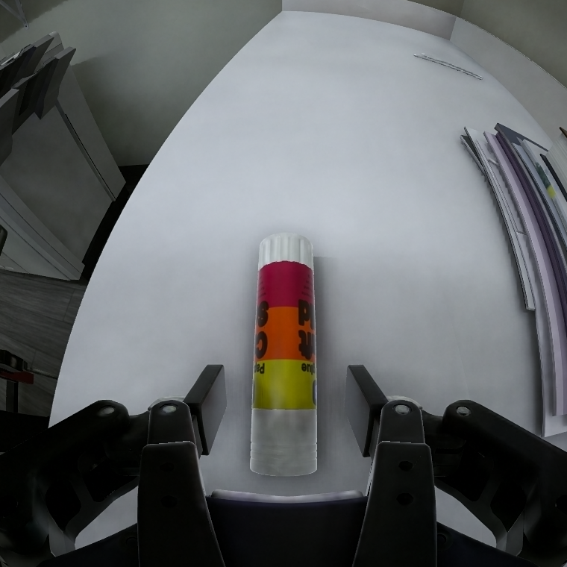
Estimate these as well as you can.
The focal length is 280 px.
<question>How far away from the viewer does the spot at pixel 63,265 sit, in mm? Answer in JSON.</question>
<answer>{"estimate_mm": 879}</answer>
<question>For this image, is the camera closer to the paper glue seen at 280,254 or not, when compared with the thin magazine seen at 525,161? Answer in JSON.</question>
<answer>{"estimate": true}</answer>
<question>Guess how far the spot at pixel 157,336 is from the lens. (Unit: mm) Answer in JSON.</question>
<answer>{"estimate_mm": 148}</answer>
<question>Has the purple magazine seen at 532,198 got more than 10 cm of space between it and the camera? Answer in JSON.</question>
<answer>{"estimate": true}</answer>
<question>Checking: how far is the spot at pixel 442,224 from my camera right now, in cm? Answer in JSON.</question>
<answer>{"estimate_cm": 18.5}</answer>
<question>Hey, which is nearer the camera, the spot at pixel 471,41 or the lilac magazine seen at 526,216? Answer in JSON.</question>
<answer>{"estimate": "lilac magazine seen at 526,216"}</answer>
